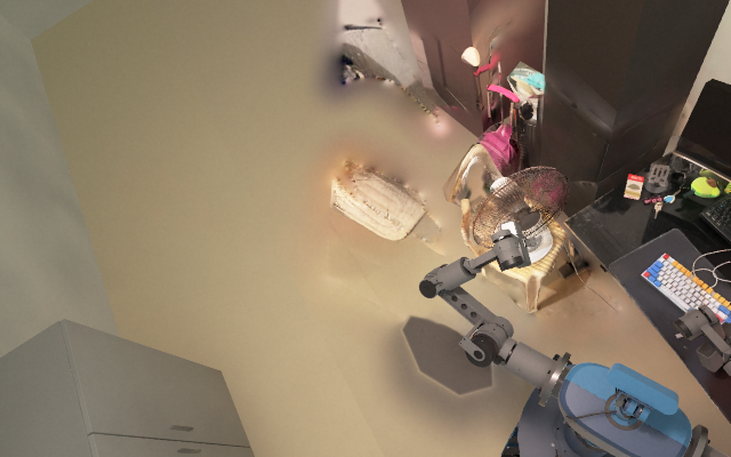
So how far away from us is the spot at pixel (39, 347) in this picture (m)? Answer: 1.94 m
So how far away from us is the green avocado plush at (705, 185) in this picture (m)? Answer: 1.99 m
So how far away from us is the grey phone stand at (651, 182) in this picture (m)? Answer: 2.06 m
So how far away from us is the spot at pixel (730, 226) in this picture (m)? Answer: 1.93 m
